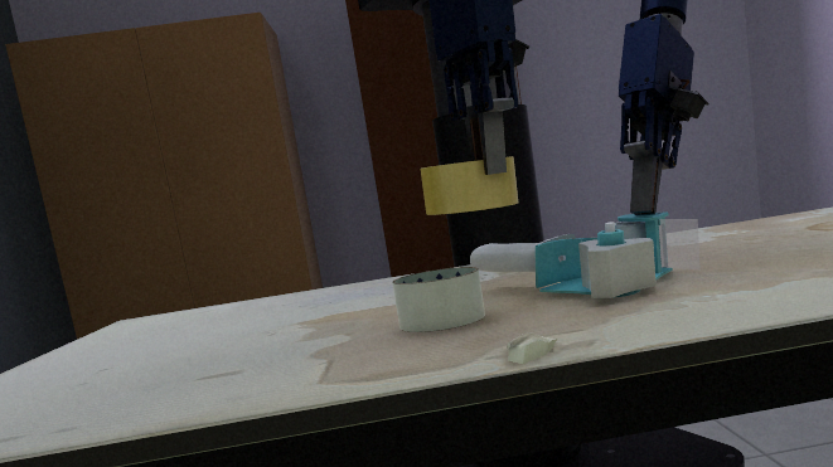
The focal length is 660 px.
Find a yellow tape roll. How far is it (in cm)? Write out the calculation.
Pixel: (464, 190)
Opposite edges: (423, 192), (516, 180)
Apparent size = sqrt((516 - 423)**2 + (192 - 180)**2) = 94 px
True size ~ 9.4 cm
Distance = focal length * true size / apparent size = 660 * 9.4 / 94 = 66.0 cm
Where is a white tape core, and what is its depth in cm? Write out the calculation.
Pixel: (451, 293)
Opposite edges: (396, 307), (481, 292)
Apparent size = sqrt((481 - 396)**2 + (307 - 292)**2) = 86 px
True size ~ 7.8 cm
Distance = focal length * true size / apparent size = 660 * 7.8 / 86 = 59.9 cm
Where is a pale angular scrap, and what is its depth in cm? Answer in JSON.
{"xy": [522, 344], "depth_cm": 44.8}
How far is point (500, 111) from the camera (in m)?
0.615
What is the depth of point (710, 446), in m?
1.087
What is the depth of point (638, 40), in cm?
66.9
